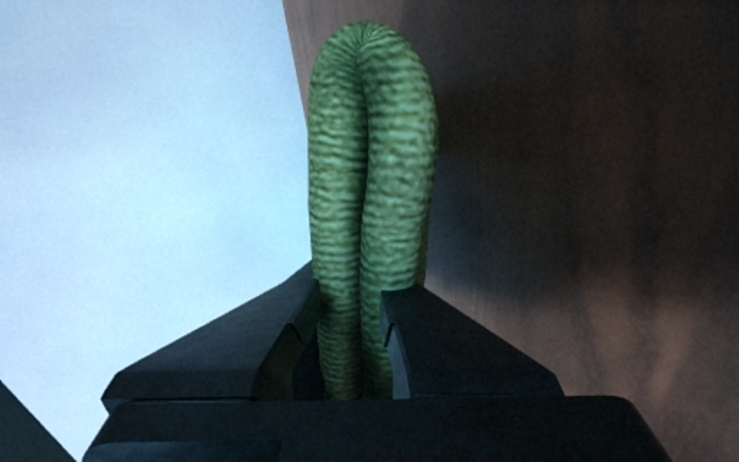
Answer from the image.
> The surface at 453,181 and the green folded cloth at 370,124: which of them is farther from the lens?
the surface at 453,181
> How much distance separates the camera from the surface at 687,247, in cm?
10 cm
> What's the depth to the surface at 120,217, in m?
0.35 m
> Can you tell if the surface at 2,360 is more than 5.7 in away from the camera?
yes
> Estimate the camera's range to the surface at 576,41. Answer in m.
0.11 m
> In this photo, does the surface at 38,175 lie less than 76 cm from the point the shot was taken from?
yes
